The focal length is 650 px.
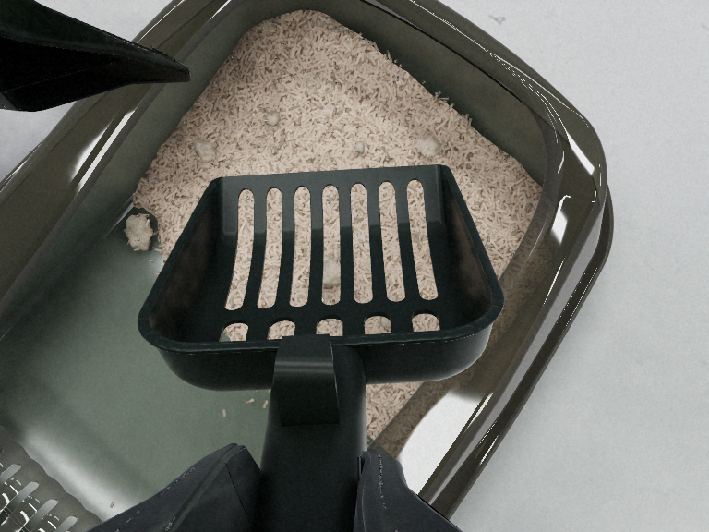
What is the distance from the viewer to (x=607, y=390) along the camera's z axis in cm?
37.0

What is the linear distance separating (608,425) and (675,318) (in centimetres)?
7.7

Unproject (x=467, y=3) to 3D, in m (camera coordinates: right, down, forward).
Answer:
(0.077, -0.179, 0.446)

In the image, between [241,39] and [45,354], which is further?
[241,39]

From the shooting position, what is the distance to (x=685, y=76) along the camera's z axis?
17.08 inches

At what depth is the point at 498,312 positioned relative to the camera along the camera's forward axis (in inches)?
6.91

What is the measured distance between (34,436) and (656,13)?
472mm

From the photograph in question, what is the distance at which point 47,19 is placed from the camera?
0.816 feet

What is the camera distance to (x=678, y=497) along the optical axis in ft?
1.160

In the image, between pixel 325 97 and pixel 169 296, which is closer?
pixel 169 296

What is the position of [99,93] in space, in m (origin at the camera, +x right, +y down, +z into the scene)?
(-0.119, -0.080, 0.305)

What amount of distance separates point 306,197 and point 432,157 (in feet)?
0.254

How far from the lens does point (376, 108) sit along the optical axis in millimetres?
385

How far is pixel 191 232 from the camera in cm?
22.8

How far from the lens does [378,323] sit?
0.364 m

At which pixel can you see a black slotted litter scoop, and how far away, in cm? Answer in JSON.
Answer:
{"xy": [182, 303], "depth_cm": 21.3}

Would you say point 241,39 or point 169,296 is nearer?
point 169,296

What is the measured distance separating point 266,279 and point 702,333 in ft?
0.837
